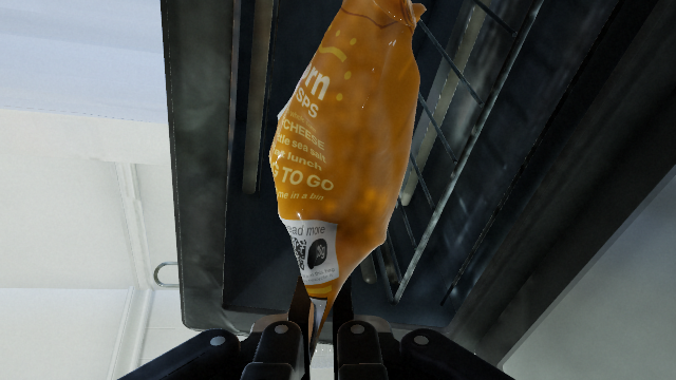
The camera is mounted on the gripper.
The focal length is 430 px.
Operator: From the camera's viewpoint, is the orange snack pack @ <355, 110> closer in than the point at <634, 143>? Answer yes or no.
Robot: yes
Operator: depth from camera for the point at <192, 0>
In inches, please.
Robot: roughly 5.2 inches
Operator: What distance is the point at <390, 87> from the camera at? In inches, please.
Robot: roughly 4.3 inches
